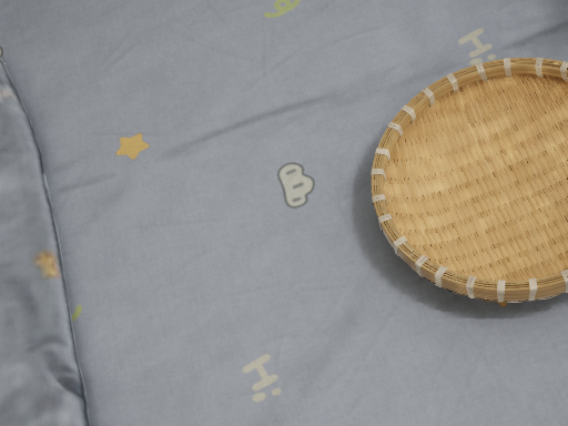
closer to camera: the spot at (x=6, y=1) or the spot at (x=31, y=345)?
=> the spot at (x=31, y=345)
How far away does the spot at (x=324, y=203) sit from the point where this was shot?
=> approximately 1.58 metres
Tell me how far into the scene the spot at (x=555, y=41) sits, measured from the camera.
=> approximately 1.64 metres
